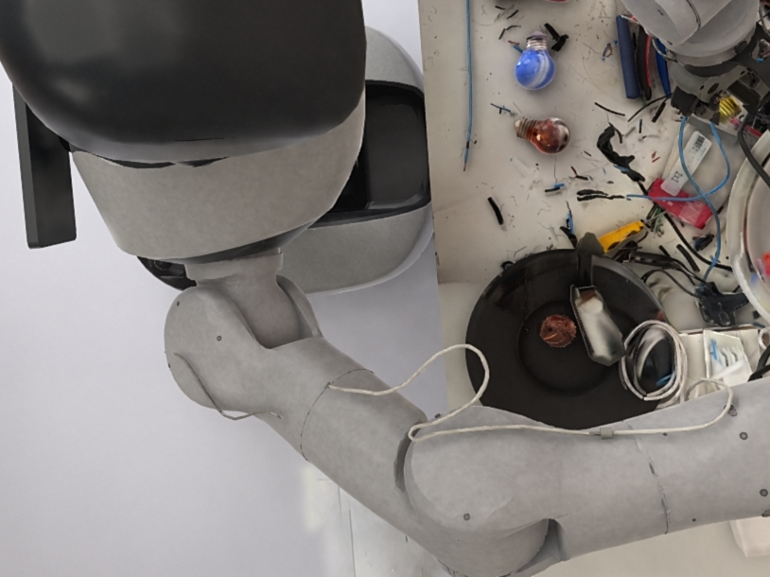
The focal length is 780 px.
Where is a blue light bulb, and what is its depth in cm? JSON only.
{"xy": [533, 65], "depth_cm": 94.6}
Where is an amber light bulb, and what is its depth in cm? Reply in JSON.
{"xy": [557, 140], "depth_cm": 94.2}
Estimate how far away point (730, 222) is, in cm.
89.9
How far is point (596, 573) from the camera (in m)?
0.978
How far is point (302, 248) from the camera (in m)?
1.671
